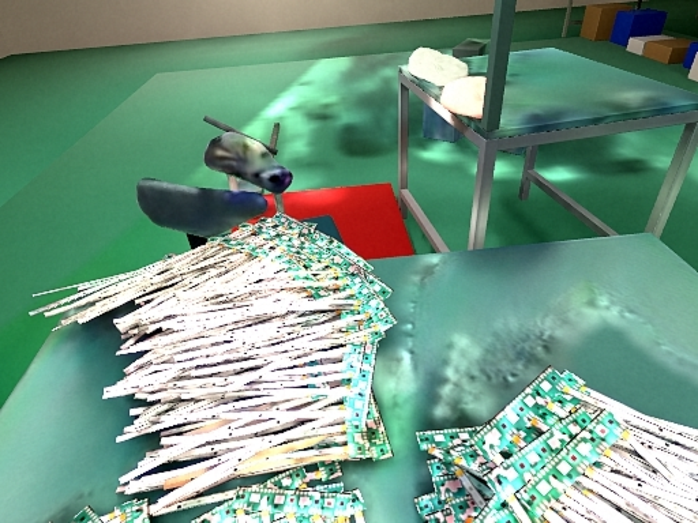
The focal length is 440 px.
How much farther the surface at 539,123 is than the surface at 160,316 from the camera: 28.4 inches.
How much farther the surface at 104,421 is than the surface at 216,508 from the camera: 3.9 inches.
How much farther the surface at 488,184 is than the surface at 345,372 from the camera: 34.2 inches.
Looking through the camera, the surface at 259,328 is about 21.8 inches away.
